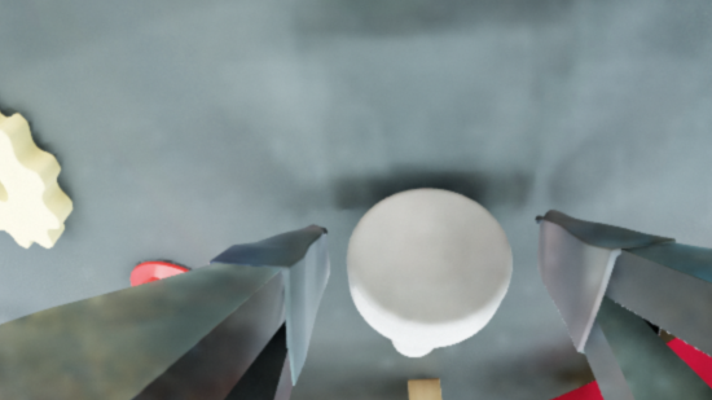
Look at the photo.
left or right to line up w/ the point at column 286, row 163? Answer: left
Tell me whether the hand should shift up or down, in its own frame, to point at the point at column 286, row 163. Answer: up
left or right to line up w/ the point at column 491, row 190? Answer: right
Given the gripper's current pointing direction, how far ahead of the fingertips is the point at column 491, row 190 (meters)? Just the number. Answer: 0.009
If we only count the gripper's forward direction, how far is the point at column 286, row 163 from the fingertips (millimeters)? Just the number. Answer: 7
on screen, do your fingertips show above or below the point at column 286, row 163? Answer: below
